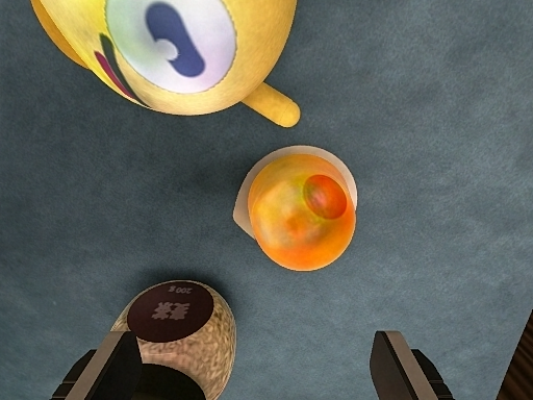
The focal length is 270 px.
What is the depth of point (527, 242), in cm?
22.3
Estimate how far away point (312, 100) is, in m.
0.184
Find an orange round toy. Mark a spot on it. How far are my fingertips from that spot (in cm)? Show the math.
Where the fingertips would meet: at (256, 336), depth: about 10.1 cm
Orange round toy: at (300, 192), depth: about 15.6 cm
Forward = object depth - fingertip depth = 15.6 - 10.1 = 5.5 cm
Right of the fingertips: about 2.3 cm
Down from the fingertips: about -5.5 cm
Straight-line distance = sqrt(forward^2 + right^2 + down^2) = sqrt(5.5^2 + 2.3^2 + (-5.5)^2) = 8.1 cm
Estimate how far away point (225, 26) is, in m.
0.084
